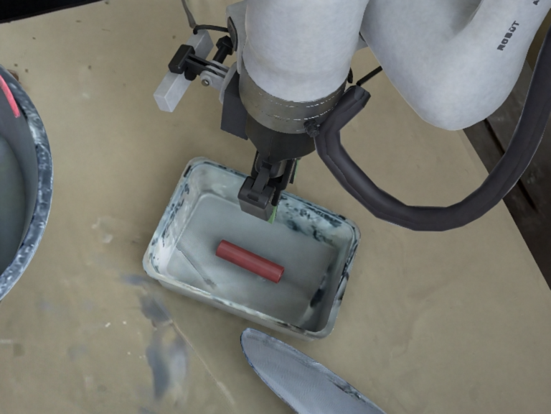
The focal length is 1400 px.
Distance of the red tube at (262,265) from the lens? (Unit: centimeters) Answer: 133
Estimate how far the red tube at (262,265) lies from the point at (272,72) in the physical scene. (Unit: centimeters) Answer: 29
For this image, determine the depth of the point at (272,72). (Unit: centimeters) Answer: 109
